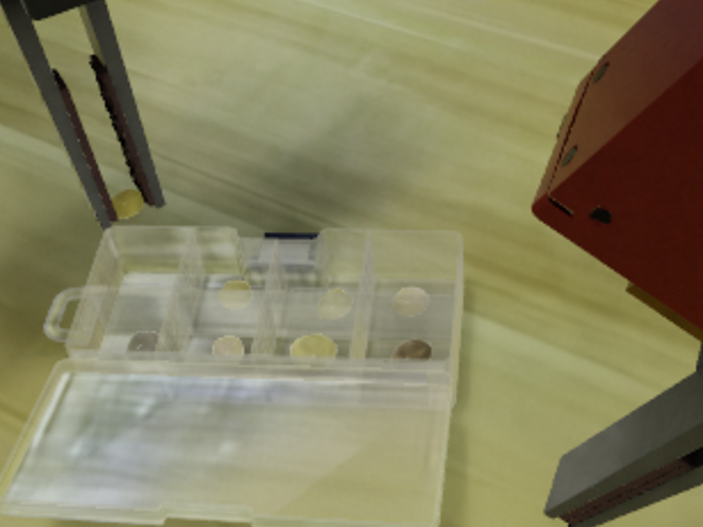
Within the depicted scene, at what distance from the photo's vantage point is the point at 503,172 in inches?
19.41

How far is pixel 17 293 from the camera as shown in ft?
1.549

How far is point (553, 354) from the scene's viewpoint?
42.4cm

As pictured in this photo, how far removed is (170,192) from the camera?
0.504 m

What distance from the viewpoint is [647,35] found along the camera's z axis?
0.726 feet

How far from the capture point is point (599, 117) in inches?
8.59

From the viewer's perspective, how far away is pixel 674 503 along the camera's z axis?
14.87 inches

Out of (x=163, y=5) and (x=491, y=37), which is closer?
(x=491, y=37)

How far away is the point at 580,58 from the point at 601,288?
0.468 ft

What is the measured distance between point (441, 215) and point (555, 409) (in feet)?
0.351

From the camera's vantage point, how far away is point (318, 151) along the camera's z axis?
1.683 feet

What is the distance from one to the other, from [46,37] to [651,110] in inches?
17.84

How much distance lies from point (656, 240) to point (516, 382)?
0.206m

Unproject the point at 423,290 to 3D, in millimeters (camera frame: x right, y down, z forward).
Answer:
(28, 11, 443)

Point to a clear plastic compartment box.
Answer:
[215, 416]

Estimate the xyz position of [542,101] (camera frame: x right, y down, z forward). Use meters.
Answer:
(0.086, -0.073, 0.522)
